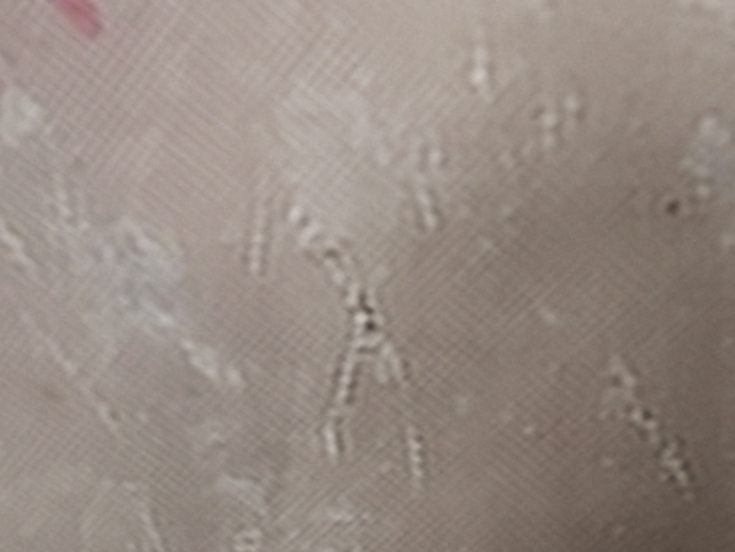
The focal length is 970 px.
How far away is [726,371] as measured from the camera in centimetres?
7.8

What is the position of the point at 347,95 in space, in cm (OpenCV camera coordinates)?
(-0.1, -1.3, 7.1)

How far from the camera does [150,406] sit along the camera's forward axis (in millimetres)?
90

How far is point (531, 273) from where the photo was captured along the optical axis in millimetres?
76

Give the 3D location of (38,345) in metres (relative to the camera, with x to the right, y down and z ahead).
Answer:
(-0.028, 0.006, 0.089)

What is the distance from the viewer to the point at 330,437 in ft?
0.292

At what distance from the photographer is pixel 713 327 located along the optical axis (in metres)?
0.076

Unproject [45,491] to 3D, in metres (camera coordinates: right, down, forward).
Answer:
(-0.029, 0.020, 0.098)

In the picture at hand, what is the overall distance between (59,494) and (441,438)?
3.7 cm

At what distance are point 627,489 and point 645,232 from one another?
26 mm

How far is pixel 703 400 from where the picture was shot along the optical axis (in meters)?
0.080

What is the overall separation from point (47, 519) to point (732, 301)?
6.7cm

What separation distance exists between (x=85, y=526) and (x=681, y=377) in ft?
0.191

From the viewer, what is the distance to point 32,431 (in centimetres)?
9.4

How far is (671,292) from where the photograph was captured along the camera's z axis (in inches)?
2.95

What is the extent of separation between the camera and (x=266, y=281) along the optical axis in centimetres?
8.1
